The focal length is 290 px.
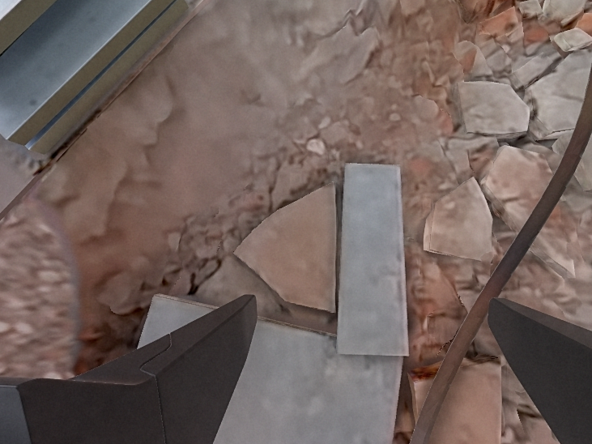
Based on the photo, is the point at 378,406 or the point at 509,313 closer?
the point at 509,313

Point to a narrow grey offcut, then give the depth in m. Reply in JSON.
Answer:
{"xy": [369, 236], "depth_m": 0.148}

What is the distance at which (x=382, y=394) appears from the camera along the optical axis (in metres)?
0.14

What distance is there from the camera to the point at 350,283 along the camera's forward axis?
14.5 cm

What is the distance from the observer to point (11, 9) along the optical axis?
11.1 centimetres

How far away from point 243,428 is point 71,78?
0.572 feet

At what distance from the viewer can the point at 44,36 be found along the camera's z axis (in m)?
0.13

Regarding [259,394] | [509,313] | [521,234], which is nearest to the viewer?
[509,313]

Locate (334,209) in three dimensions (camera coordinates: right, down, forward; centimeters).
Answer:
(2.5, -0.8, 16.8)

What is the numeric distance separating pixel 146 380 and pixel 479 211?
165 millimetres

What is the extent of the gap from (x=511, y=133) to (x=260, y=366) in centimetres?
19.4

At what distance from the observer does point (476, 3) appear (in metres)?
0.17

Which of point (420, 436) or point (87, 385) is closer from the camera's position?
point (87, 385)

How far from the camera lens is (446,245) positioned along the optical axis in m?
0.15

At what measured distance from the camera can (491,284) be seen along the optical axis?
0.415ft

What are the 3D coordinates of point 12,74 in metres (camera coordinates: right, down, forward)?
(-0.120, -0.064, 0.130)

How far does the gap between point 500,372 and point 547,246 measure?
67 mm

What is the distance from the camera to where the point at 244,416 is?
0.15 metres
